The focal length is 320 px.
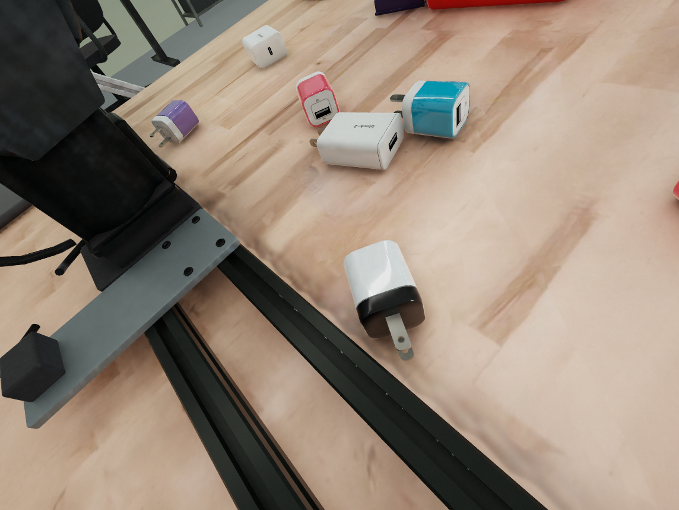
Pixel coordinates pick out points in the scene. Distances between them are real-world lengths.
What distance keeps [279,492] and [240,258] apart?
123mm

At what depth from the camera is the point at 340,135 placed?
225mm

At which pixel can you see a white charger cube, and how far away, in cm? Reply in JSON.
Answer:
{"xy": [376, 283], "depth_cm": 14.1}

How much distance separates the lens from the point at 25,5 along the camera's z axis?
13.0 cm

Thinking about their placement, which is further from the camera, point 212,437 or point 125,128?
point 125,128

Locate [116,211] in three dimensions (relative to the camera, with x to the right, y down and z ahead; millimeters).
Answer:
(-135, -26, 188)

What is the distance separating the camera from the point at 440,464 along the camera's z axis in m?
0.11

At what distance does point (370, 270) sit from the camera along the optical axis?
0.15m

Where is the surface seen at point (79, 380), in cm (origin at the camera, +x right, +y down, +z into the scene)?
(-13.8, 6.6, 16.2)

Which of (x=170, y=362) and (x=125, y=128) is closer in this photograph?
(x=170, y=362)

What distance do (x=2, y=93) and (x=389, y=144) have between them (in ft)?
0.64

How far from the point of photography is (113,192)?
18.3 centimetres

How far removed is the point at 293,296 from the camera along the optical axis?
16.1 centimetres

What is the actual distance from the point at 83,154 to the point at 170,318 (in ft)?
0.32

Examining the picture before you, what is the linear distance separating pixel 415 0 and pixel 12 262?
42.4cm

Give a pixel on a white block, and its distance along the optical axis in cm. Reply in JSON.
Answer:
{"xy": [273, 46], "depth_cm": 38.3}

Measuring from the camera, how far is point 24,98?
0.13 m

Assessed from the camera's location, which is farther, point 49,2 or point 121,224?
point 121,224

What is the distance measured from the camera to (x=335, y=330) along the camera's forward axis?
0.14 m
